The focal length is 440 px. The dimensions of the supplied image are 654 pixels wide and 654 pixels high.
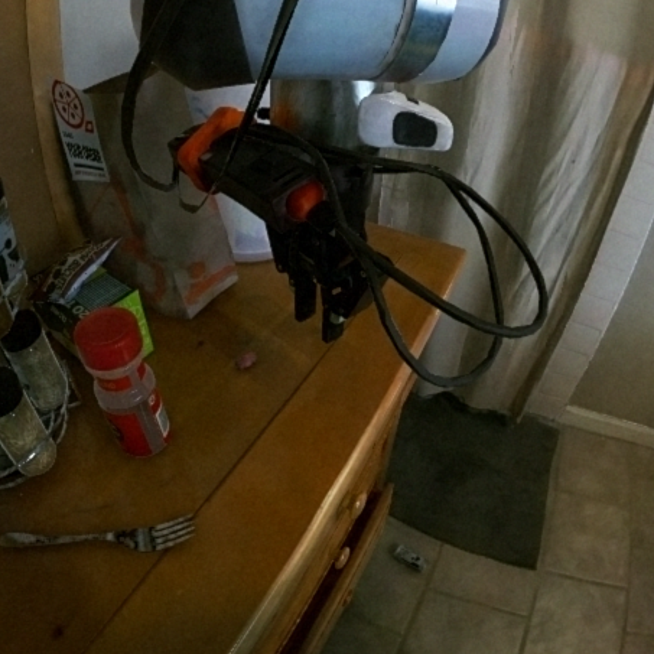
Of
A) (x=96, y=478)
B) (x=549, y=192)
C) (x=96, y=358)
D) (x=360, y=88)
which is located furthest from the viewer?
(x=549, y=192)

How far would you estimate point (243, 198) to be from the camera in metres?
0.237

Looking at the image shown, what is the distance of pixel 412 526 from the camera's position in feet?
3.934

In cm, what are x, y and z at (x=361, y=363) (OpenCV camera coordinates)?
(3.7, 3.9, 47.2)

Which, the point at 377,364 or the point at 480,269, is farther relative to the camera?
the point at 480,269

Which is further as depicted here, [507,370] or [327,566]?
[507,370]

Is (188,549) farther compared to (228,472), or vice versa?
(228,472)

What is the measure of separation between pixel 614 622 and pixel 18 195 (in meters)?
1.595

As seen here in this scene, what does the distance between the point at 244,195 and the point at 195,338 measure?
291 mm

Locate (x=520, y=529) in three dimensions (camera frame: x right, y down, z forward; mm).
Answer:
(571, 640, 1166)

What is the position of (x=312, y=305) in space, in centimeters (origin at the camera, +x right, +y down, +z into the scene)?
(-1.4, -2.0, 41.7)

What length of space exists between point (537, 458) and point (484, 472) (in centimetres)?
21.8

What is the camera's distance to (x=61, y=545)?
282mm

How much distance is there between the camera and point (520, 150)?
960 millimetres

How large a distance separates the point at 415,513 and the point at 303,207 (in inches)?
48.32

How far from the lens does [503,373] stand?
131.8 centimetres

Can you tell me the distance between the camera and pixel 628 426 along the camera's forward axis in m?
1.370

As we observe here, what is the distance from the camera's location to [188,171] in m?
0.262

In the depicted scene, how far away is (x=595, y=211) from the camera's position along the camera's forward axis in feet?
3.004

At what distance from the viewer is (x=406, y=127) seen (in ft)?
0.860

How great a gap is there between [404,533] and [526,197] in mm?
996

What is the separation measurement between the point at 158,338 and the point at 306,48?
0.402m

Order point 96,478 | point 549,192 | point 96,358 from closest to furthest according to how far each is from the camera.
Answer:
1. point 96,358
2. point 96,478
3. point 549,192
